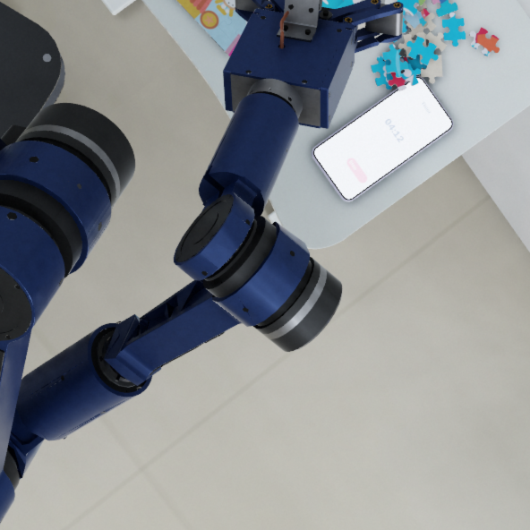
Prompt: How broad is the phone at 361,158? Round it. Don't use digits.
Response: Eight centimetres

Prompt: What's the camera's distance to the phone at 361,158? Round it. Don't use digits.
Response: One hundred seventy-five centimetres

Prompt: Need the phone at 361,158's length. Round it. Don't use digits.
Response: Seventeen centimetres

